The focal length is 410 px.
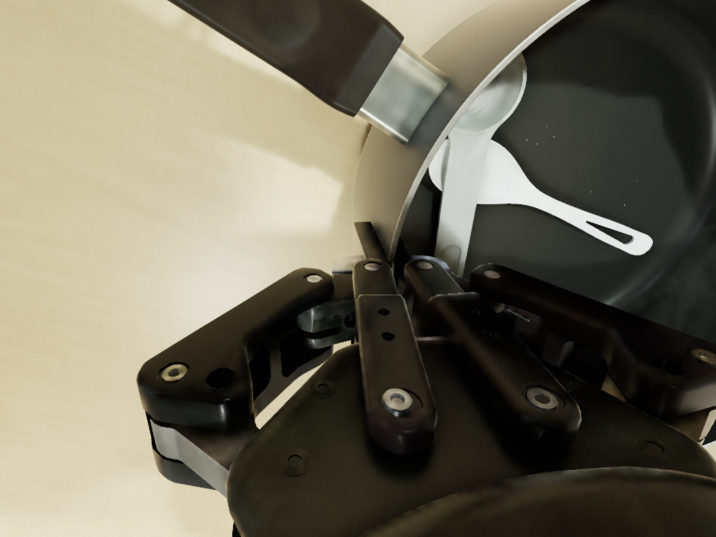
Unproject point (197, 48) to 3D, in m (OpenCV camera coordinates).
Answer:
(-0.076, -0.104, 0.181)

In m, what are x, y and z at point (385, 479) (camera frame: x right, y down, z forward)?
(0.004, 0.033, 0.069)

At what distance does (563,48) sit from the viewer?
0.654 feet

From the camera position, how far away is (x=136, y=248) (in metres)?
0.23

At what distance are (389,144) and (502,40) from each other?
0.05 meters

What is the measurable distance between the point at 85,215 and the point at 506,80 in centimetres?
22.7

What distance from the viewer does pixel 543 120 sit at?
215 mm

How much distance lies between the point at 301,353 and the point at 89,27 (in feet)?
0.58

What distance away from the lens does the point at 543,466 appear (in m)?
0.07

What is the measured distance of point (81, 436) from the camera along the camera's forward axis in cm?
29.1

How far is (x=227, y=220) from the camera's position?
0.23 metres

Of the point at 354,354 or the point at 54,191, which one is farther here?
the point at 54,191

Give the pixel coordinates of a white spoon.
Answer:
(502, 167)

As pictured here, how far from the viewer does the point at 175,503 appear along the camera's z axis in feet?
1.11

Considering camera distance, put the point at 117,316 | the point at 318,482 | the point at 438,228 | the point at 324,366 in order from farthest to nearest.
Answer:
the point at 117,316
the point at 438,228
the point at 324,366
the point at 318,482

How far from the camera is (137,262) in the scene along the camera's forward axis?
230 millimetres

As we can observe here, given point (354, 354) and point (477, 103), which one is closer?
point (354, 354)

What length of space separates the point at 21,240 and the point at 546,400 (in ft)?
0.86
